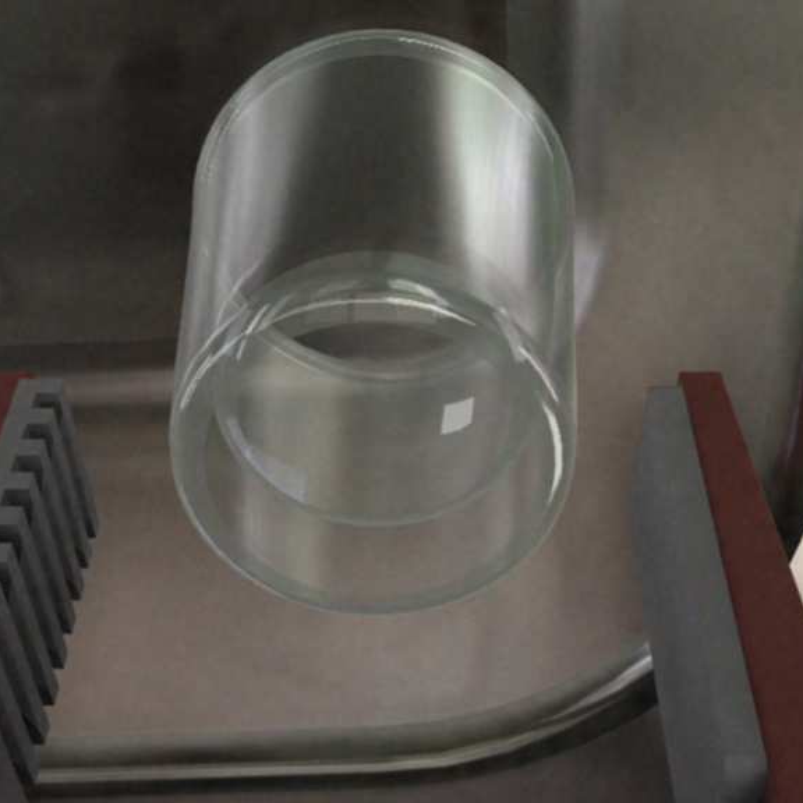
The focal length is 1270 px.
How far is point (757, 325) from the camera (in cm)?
12.7
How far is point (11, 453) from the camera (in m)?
0.110
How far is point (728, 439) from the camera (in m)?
0.112
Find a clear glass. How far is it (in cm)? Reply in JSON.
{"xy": [358, 248], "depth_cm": 11.9}
